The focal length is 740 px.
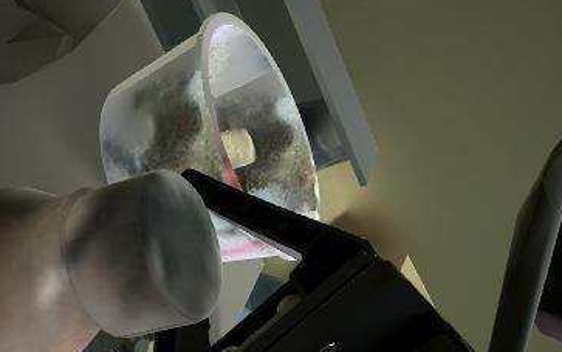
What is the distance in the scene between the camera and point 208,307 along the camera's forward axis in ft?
0.388

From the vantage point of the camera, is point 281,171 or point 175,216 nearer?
point 175,216

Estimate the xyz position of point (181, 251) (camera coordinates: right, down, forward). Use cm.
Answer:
(-1.6, 1.2, 11.5)

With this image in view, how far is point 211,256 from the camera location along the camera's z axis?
0.124 metres

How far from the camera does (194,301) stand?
115 millimetres

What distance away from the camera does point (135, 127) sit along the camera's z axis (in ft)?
0.824

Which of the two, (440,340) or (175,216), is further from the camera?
(440,340)

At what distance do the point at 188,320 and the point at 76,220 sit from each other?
0.076 ft

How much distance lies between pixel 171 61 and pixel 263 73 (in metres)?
0.061

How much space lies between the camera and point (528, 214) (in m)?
0.110

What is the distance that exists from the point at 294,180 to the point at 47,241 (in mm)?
204

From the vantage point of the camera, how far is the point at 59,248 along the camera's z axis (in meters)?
0.113

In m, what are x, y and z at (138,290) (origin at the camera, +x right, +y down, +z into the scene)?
(-0.021, 0.017, 0.108)

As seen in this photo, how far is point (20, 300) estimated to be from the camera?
11.4 cm

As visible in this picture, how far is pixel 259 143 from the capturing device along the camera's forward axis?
1.050 ft

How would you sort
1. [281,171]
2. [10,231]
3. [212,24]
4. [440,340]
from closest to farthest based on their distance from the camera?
[10,231] → [440,340] → [212,24] → [281,171]

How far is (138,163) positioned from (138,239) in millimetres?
146
